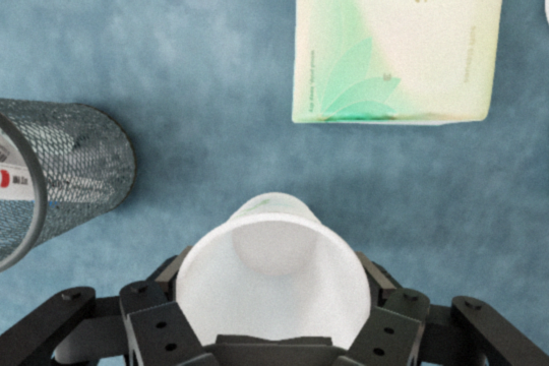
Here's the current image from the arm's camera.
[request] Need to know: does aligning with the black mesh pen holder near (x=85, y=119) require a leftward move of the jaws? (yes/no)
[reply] Yes.
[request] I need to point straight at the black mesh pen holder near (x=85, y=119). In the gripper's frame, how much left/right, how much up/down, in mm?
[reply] left by 117, then up by 71
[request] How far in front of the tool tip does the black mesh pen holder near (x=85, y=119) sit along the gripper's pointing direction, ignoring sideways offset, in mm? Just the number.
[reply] 56
